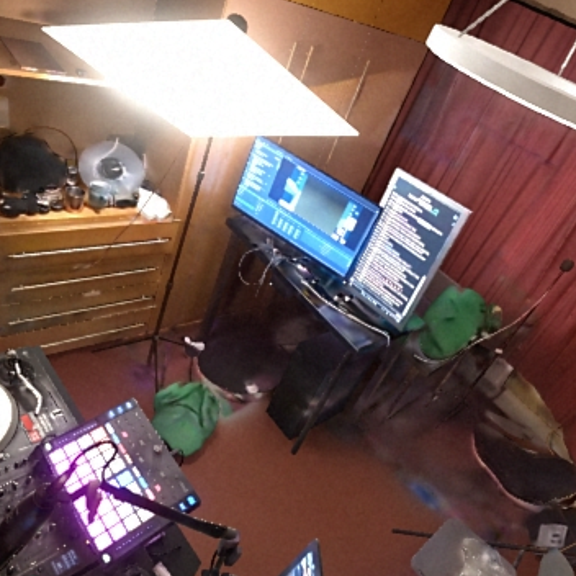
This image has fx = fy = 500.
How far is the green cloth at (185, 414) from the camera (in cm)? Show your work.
Physical size ~ 33.7 cm
Edges: (162, 391), (209, 438)
Apparent size = sqrt((209 - 162)**2 + (438 - 391)**2) = 66 px
Depth = focal length * physical size / apparent size = 500 * 33.7 / 66 = 255.3 cm
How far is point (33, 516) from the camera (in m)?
0.702
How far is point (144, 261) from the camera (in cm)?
253.3
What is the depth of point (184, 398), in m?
2.528
